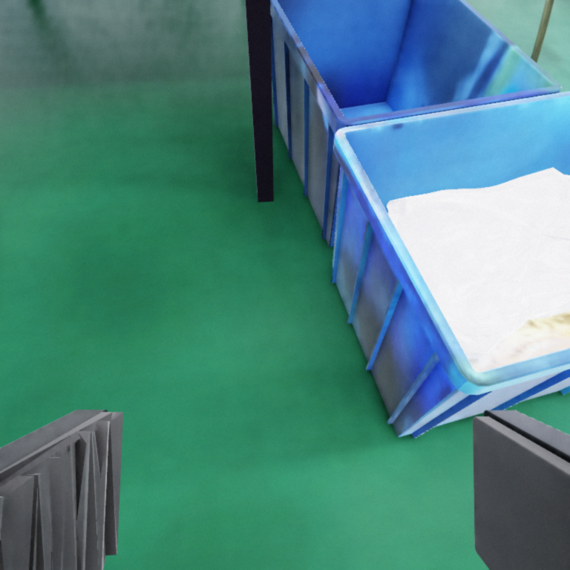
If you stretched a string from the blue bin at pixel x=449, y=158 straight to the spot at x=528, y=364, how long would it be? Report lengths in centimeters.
I'd say 38.0 centimeters.

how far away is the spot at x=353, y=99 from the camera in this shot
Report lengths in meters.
Approximately 1.070 meters.

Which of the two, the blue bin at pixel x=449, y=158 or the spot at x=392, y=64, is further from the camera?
the spot at x=392, y=64

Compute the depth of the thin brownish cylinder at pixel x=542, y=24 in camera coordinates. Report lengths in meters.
Maybe 0.670 meters.

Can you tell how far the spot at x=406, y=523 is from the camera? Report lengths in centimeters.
Roughly 56.2 centimeters from the viewpoint.

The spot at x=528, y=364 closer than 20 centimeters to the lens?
Nope.

